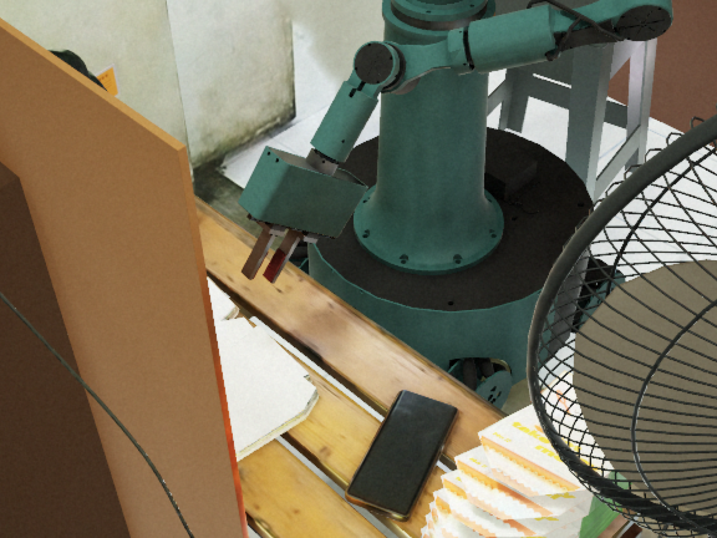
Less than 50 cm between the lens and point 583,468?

No

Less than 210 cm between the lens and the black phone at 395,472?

Yes

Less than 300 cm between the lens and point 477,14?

Yes

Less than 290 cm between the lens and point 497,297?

Yes

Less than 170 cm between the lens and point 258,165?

Yes

